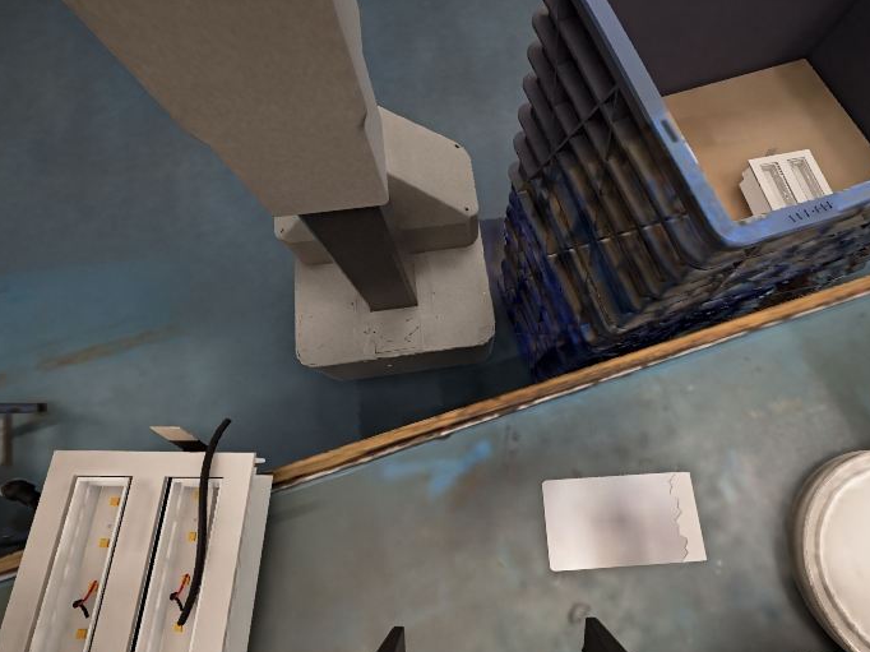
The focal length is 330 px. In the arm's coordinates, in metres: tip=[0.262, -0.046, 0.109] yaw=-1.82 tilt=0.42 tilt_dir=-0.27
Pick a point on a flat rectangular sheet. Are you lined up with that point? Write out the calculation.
Flat rectangular sheet: at (625, 502)
Where the gripper would land: (483, 539)
Gap right in the picture ≈ 0.088 m
Gap up in the picture ≈ 0.021 m
Picture right, in the arm's axes = (cos(yaw), sin(yaw)) = (cos(-1.82), sin(-1.82)) = (-0.247, -0.969)
Picture up, in the arm's axes = (-sin(yaw), cos(yaw)) = (0.969, -0.247)
Move = gap right × picture right + gap up × picture up = 0.088 × (-0.247, -0.969) + 0.021 × (0.969, -0.247) = (-0.001, -0.090) m
New position = tip + move = (0.262, -0.046) + (-0.001, -0.090) = (0.261, -0.136) m
Length of the move = √((-0.001)² + (-0.090)²) = 0.090 m
Lined up (within 0.02 m)? 0.090 ≥ 0.02, so no
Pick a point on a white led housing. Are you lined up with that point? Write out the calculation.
White led housing: at (132, 521)
Where the gripper would land: (483, 539)
Gap right in the picture ≈ -0.176 m
Gap up in the picture ≈ 0.019 m
Picture right, in the arm's axes = (cos(yaw), sin(yaw)) = (cos(-1.82), sin(-1.82)) = (-0.247, -0.969)
Picture up, in the arm's axes = (-sin(yaw), cos(yaw)) = (0.969, -0.247)
Move = gap right × picture right + gap up × picture up = -0.176 × (-0.247, -0.969) + 0.019 × (0.969, -0.247) = (0.062, 0.166) m
New position = tip + move = (0.262, -0.046) + (0.062, 0.166) = (0.324, 0.120) m
Length of the move = √(0.062² + 0.166²) = 0.177 m
Lined up (within 0.02 m)? 0.177 ≥ 0.02, so no
